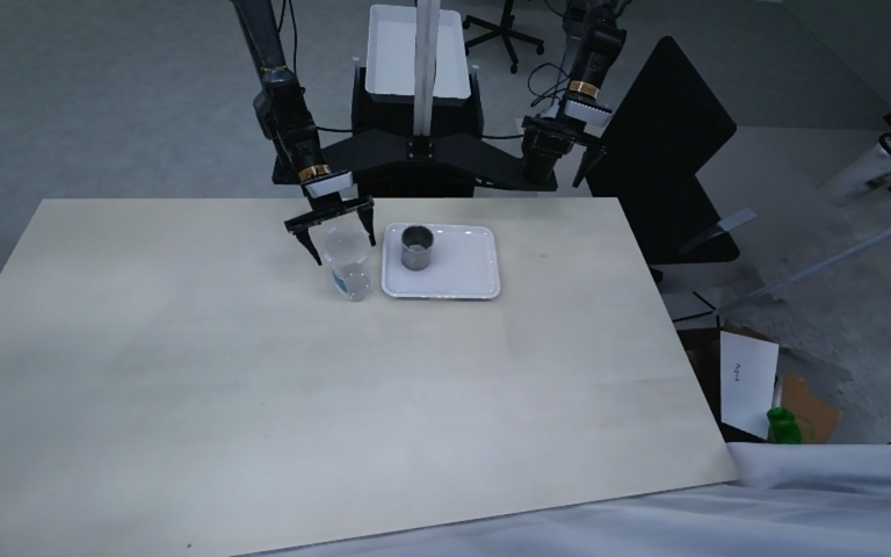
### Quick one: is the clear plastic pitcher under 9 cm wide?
yes

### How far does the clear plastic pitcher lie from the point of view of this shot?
68.6 cm

